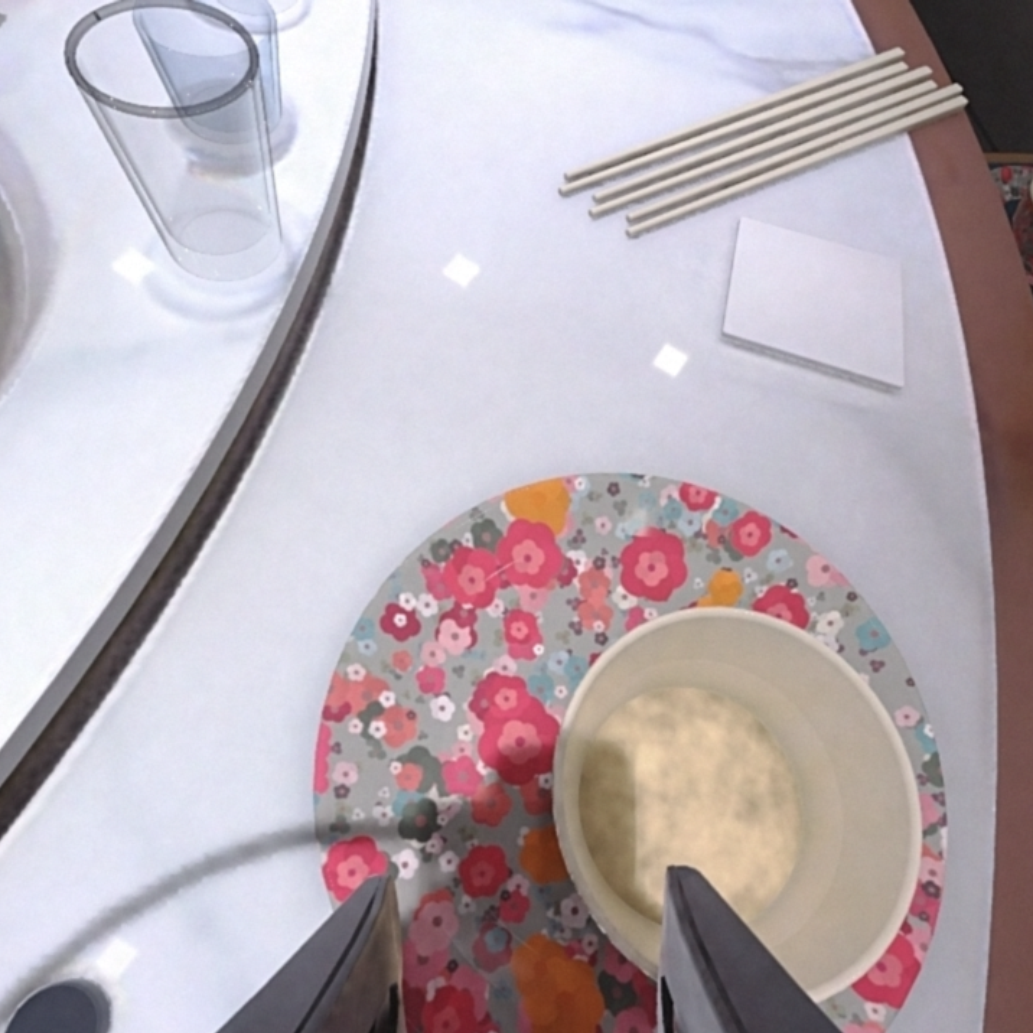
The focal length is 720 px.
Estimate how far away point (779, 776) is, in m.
0.243
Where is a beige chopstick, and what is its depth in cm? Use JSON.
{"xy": [883, 59], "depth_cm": 45.5}
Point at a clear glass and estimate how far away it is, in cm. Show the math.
Location: (139, 71)
Edge pixels: (124, 170), (264, 92)
Size in the image = sqrt((264 - 124)^2 + (170 - 92)^2) = 160 px
Actual size: about 5.2 cm
Depth = focal length * actual size / size in the image = 720 * 5.2 / 160 = 23.4 cm
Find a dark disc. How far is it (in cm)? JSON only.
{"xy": [62, 1017], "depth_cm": 19.9}
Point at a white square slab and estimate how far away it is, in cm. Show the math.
Location: (784, 283)
Edge pixels: (730, 278), (902, 326)
Size in the image = sqrt((902 - 730)^2 + (326 - 278)^2) = 179 px
Actual size: about 9.2 cm
Depth = focal length * actual size / size in the image = 720 * 9.2 / 179 = 37.0 cm
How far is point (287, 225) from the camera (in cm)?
29.3
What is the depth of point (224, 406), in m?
0.256
